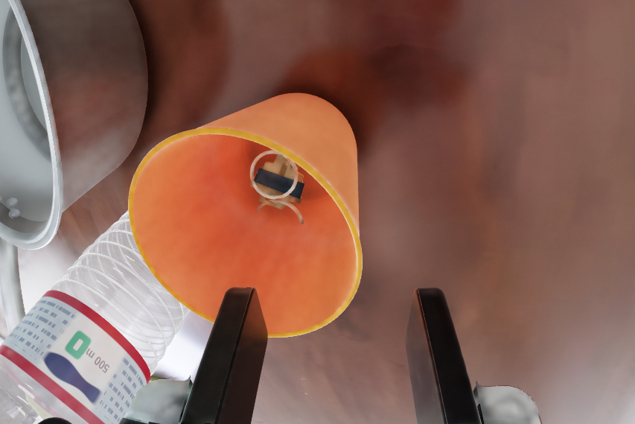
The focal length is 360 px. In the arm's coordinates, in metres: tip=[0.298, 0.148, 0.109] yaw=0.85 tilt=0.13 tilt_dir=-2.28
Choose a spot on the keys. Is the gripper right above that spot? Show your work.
Keys: pixel (266, 182)
Spot straight below the gripper: (357, 199)
Offset right in the picture: about -0.044 m
Offset up in the picture: about -0.008 m, after correcting for the viewing angle (in raw pixels, the point is above the landing spot)
Picture right, in the arm's axes = (cos(yaw), sin(yaw)) = (cos(0.85), sin(0.85)) = (0.660, 0.751)
Picture up, in the arm's axes = (-sin(yaw), cos(yaw)) = (-0.751, 0.660)
Move = offset right * picture right + offset up * picture up = -0.044 * (0.660, 0.751) + (-0.008) * (-0.751, 0.660) = (-0.023, -0.038) m
New position = tip + move = (0.298, 0.148) + (-0.023, -0.038) = (0.275, 0.110) m
Length of the move = sqrt((-0.023)^2 + (-0.038)^2) = 0.044 m
Lined up (within 0.02 m)? 0.044 >= 0.02, so no
